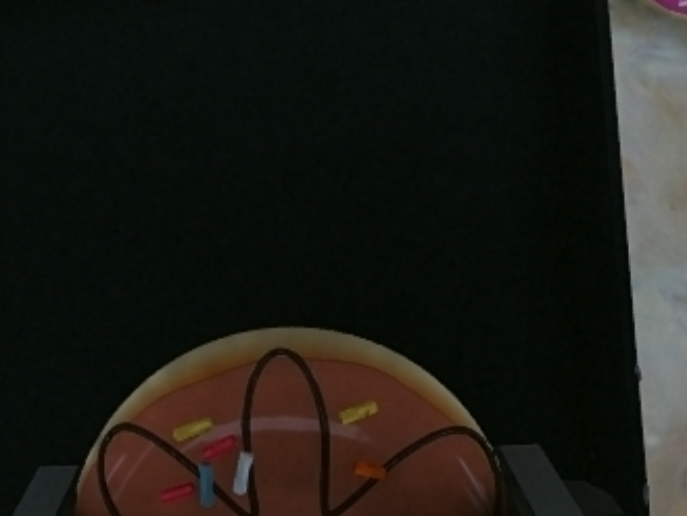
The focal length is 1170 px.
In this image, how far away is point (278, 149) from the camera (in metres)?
0.201

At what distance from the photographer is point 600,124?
17.9 centimetres

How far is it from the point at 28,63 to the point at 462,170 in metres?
0.077

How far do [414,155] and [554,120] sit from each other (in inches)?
0.97

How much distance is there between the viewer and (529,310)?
0.210 m

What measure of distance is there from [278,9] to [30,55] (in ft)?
0.141

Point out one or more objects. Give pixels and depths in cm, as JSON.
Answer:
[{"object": "orange mini donut", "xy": [251, 418], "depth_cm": 13.0}]

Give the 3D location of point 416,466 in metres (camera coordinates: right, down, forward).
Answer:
(0.008, 0.023, 0.132)

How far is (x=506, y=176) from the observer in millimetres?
205

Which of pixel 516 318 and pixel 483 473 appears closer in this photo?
pixel 483 473

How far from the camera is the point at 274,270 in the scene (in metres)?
0.206

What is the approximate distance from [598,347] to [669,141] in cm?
17.3

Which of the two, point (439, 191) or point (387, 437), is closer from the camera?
point (387, 437)

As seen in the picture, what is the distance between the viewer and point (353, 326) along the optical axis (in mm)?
209

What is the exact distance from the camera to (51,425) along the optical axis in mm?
209

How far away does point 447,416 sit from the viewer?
0.136m

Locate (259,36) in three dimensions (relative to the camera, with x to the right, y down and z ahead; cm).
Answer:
(-1.4, -3.8, 19.7)

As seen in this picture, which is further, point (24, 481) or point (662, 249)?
point (662, 249)
